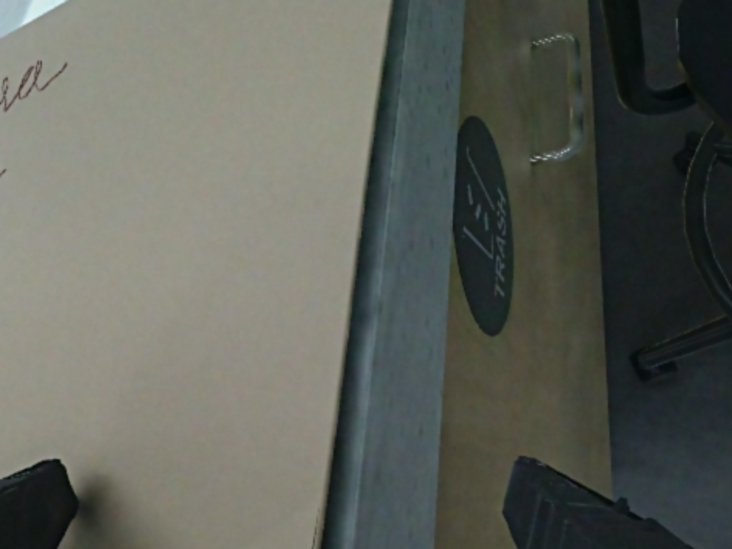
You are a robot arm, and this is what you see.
the spot at pixel <728, 61> rearward offset from the spot at pixel <366, 532>: 32 cm.
true distance the spot at pixel <366, 532> to the spot at pixel <728, 61>: 46 cm.
the spot at pixel <582, 338> farther than the black seat at pixel <726, 56> by: 16 cm.
depth of the spot at pixel <93, 213>: 11 cm.
